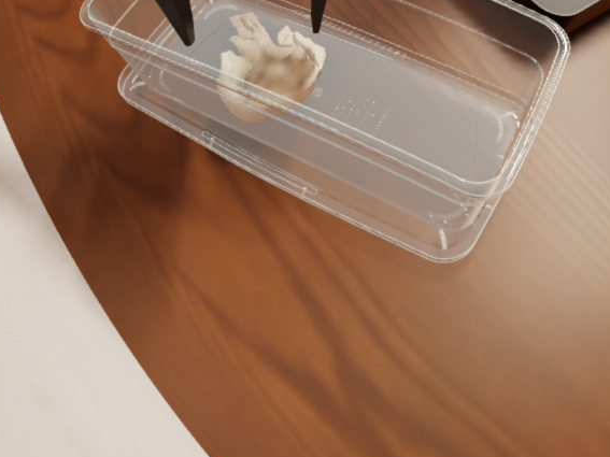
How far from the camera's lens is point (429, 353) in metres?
0.321

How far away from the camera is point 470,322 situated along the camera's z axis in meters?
0.323

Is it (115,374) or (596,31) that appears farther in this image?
(596,31)

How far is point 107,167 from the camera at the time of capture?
0.409 m

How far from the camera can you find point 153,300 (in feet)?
1.196

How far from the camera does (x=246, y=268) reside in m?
0.361

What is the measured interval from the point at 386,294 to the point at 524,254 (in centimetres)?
10.0

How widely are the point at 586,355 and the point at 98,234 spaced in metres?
0.371

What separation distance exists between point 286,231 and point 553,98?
233 mm

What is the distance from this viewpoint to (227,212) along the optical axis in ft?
1.236

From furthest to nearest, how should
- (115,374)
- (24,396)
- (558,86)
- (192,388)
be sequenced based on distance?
(558,86) → (192,388) → (115,374) → (24,396)

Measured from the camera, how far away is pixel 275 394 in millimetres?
329

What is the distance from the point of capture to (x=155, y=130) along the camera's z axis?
41.2cm

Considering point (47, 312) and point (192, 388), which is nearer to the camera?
point (47, 312)

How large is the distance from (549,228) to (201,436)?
0.923 feet

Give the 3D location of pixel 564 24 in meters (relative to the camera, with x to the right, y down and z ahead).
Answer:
(0.201, -0.166, 0.352)

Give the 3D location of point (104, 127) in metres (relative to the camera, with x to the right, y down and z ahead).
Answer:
(-0.176, -0.086, 0.423)

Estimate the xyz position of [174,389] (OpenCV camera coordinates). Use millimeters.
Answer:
(-93, 110, 341)

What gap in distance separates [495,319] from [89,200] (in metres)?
0.324

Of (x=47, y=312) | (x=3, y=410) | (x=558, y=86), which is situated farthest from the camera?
(x=558, y=86)

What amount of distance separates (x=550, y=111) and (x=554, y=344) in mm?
182

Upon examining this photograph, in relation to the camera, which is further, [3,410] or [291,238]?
[291,238]

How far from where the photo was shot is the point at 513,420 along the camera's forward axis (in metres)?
0.297
